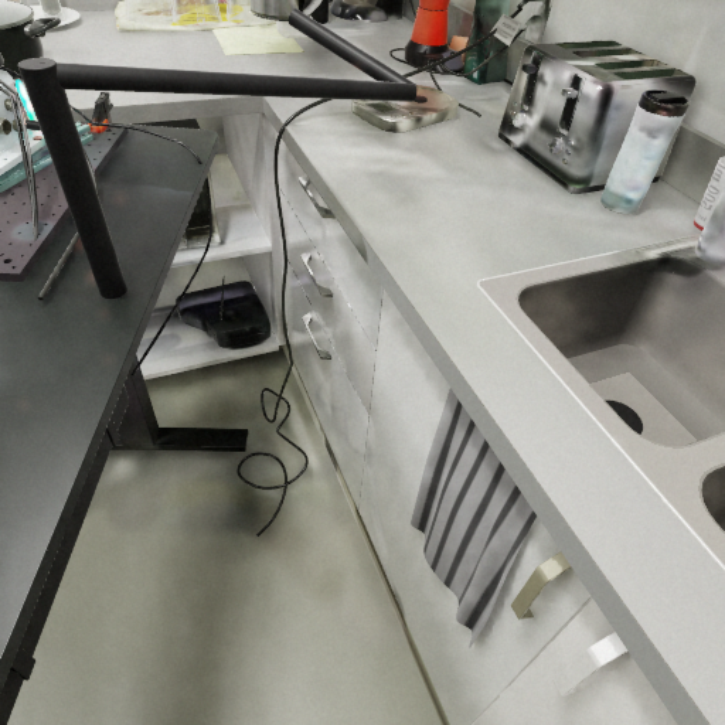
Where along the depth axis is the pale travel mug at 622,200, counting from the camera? 91.5 centimetres.
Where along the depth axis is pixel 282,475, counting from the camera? 157.9 centimetres.
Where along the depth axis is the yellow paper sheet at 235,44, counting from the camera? 146.1 centimetres.
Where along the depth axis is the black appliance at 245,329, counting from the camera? 176.2 centimetres.
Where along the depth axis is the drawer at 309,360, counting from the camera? 153.5 centimetres.
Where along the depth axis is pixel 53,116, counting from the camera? 50.4 centimetres.
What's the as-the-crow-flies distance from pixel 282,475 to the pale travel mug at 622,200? Roughly 112.9 centimetres in a straight line.
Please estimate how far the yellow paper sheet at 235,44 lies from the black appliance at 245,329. It's about 81.6 centimetres.
